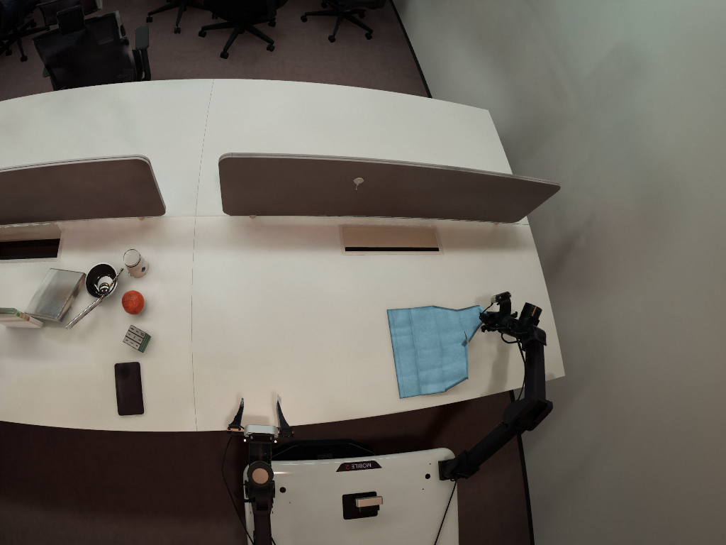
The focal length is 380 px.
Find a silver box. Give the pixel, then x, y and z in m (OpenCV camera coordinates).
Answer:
[62,281], at (-0.957, 0.028, 0.930)

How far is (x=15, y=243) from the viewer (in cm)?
100.2

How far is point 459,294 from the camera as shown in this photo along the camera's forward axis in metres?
1.366

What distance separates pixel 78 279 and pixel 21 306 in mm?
272

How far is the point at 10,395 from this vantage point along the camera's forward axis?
78.6 centimetres

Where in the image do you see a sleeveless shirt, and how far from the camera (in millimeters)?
[427, 351], 1235 millimeters

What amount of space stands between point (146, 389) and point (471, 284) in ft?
3.912

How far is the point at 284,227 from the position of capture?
49.76 inches

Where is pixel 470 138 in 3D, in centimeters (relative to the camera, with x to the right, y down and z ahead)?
(52.2, -64.9, 169.6)

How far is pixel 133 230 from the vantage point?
3.617 feet

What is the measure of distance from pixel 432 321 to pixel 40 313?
52.06 inches

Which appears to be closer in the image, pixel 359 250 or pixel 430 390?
pixel 430 390

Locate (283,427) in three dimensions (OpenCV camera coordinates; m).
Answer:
(-0.197, 0.383, 0.860)

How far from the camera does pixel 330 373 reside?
1136 mm

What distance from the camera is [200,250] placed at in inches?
45.30

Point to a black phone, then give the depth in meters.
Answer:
(123, 387), 0.925 meters

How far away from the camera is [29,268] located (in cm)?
93.8

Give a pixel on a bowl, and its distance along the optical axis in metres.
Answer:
(101,281), 1.014 metres

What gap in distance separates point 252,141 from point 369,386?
99.6cm

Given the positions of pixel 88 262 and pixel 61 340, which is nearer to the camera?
pixel 61 340

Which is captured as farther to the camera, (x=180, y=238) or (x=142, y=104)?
(x=142, y=104)

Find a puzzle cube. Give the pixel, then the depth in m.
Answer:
(140,339), 0.949 m

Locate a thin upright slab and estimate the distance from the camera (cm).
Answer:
(21, 319), 78.9 cm
